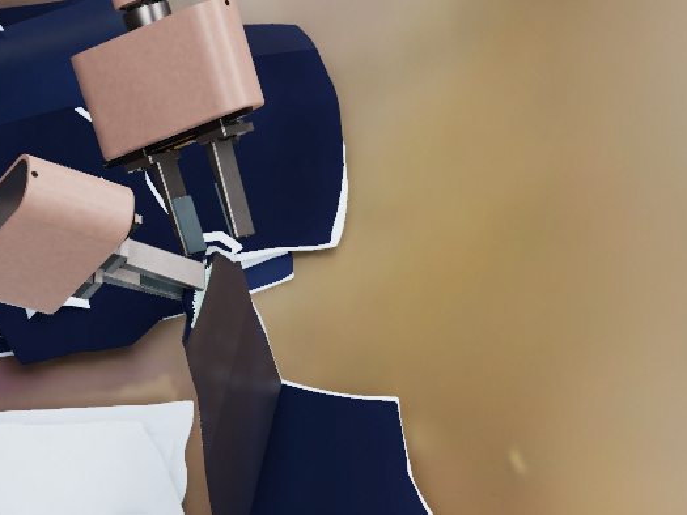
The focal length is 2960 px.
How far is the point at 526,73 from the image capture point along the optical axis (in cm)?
276.8

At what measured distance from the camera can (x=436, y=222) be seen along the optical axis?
265.2 centimetres

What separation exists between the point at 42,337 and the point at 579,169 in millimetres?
520

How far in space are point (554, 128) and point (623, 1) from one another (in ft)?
0.59

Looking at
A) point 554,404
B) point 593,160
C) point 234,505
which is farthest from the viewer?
point 593,160

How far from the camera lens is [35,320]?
2552 mm

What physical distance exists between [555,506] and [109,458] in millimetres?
374

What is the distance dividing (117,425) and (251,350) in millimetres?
191

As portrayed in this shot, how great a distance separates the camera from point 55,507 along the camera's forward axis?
2.44m

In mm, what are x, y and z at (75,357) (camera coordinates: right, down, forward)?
(-231, 86, 2549)

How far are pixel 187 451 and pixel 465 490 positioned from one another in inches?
9.27

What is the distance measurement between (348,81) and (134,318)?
0.35 metres

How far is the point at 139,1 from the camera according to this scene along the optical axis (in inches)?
86.48

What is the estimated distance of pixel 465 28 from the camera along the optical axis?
9.195ft

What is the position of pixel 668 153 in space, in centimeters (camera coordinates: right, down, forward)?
(29.8, -9.6, 271.0)

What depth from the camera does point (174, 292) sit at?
2.16 meters

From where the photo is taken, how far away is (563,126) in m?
2.73

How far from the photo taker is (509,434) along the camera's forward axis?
250.9 cm

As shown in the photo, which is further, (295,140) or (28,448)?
(295,140)

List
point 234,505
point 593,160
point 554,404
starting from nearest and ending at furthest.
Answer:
1. point 234,505
2. point 554,404
3. point 593,160

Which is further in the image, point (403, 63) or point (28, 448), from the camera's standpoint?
point (403, 63)

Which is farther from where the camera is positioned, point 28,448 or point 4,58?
point 4,58

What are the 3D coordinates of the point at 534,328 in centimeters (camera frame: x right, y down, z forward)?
(16.7, 6.2, 258.0)
